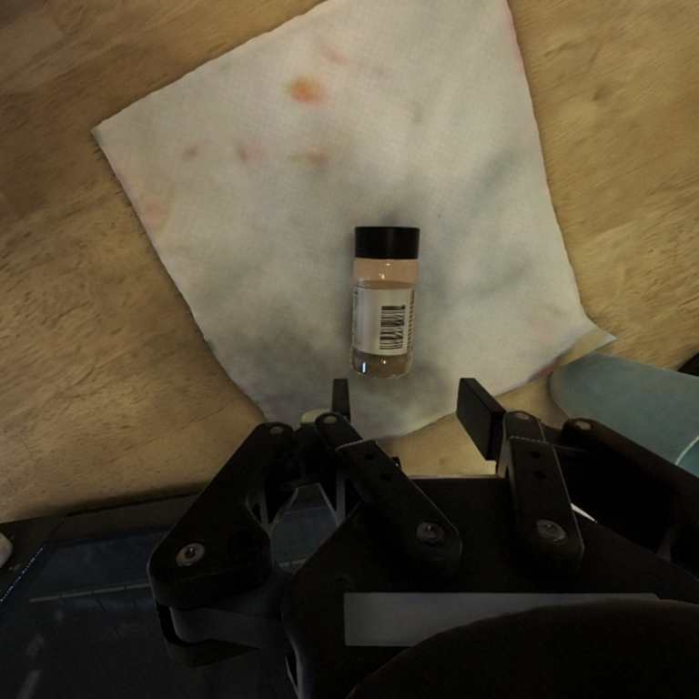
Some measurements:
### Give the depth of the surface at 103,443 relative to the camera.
30.4 centimetres.

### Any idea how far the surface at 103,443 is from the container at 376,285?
They're about 28.0 centimetres apart.

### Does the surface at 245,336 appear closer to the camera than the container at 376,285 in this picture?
no

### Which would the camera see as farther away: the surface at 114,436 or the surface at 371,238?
My answer is the surface at 114,436.

